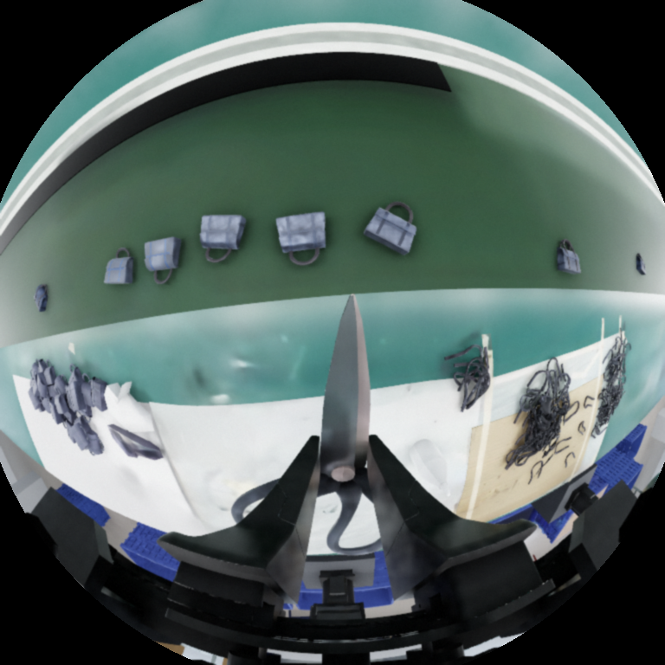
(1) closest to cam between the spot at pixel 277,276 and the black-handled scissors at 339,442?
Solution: The black-handled scissors at 339,442
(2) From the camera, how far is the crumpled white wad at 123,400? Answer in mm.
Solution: 235 mm
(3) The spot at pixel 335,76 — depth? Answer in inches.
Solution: 7.6 in
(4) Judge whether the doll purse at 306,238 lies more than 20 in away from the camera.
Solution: No
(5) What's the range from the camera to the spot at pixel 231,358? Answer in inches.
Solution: 9.6 in
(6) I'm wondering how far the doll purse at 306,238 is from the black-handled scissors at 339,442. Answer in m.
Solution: 0.179 m
